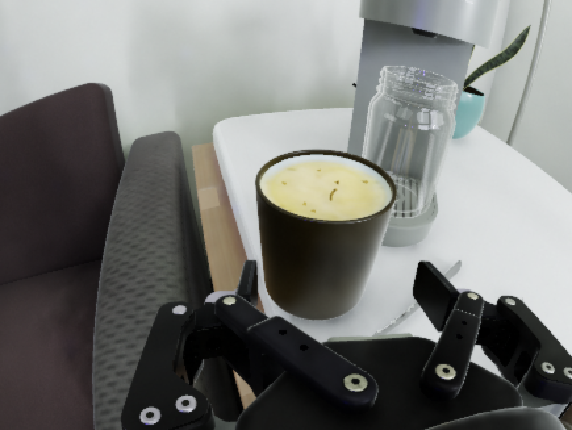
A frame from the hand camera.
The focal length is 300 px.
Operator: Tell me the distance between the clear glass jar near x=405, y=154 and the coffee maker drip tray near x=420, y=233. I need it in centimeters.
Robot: ~8 cm
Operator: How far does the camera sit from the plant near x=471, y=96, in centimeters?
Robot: About 43 cm from the camera.
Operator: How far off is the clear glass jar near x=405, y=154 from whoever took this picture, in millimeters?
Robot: It's 228 mm away.
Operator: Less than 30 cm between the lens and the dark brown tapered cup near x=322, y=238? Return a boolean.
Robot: True
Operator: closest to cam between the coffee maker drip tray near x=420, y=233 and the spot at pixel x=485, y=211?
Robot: The coffee maker drip tray near x=420, y=233 is in front.
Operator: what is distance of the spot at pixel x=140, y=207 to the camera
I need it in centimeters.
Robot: Around 43 cm.
